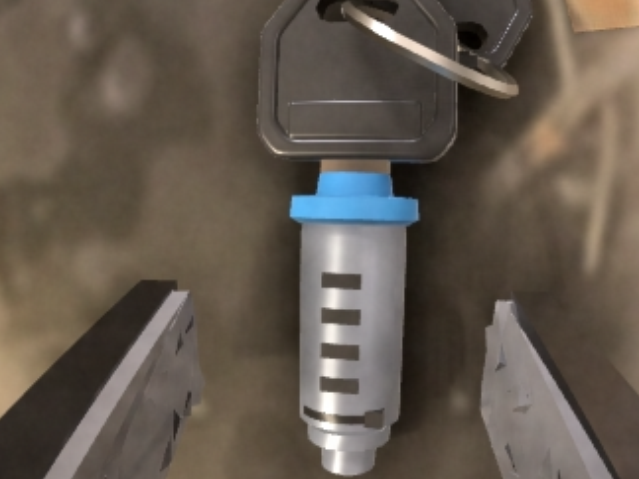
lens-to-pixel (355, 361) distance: 7 cm
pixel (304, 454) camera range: 8 cm
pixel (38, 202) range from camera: 8 cm
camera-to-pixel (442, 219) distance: 8 cm
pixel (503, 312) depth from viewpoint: 6 cm
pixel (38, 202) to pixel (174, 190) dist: 2 cm
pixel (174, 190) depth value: 8 cm
